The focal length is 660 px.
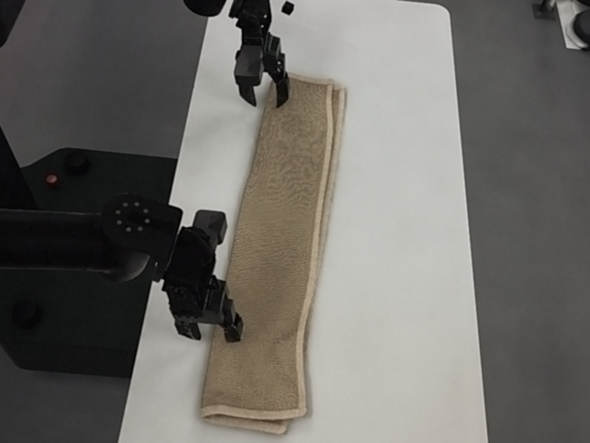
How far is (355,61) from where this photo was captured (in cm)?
156.2

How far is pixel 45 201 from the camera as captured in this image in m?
1.844

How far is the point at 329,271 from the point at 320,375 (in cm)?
20.4

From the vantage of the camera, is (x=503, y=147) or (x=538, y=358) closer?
(x=538, y=358)

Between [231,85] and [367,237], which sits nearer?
[367,237]

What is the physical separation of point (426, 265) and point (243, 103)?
1.777 ft

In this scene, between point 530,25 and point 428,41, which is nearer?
point 428,41

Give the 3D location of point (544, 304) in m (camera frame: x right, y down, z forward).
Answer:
(0.811, 0.269, 2.142)

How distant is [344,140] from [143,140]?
46.25 inches

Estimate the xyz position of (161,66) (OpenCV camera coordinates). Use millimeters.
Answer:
(-521, -604, 2609)

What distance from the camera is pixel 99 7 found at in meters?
2.769

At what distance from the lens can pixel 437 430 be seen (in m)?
1.093

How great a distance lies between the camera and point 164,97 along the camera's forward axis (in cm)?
251.9

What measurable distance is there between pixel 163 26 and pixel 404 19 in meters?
1.384

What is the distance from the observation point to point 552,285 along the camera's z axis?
2184 millimetres

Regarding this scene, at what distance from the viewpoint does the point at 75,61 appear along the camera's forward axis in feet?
8.492

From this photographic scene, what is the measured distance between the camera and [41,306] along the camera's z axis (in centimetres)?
167.1
